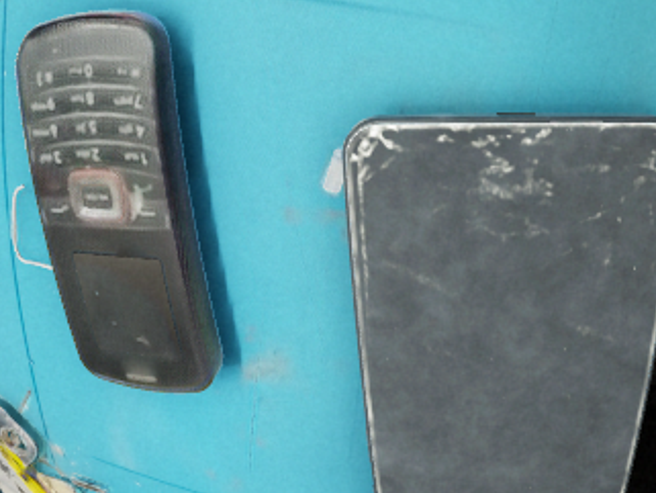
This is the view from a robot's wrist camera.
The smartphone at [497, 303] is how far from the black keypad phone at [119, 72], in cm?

10.2 centimeters

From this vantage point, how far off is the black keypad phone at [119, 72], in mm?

127 millimeters

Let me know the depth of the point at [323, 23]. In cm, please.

12.6 centimeters

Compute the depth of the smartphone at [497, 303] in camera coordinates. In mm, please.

135 millimeters

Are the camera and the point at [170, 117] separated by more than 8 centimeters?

yes

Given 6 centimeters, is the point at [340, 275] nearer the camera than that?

no

